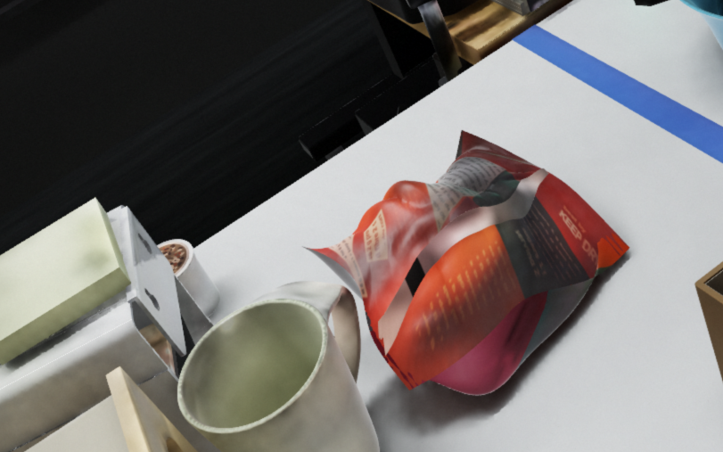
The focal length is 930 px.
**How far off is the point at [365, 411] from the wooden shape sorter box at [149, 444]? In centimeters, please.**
13.4 centimetres or so.

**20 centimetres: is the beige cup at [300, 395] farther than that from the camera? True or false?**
true

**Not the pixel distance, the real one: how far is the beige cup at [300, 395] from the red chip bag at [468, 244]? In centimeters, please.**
It's about 13.9 centimetres.

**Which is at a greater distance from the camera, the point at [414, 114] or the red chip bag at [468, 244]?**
My answer is the point at [414, 114].

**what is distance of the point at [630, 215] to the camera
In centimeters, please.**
57.4 centimetres, roughly.

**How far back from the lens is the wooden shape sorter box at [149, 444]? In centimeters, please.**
I'd say 39.6 centimetres.

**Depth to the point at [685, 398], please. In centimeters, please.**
Close to 47.0 centimetres.

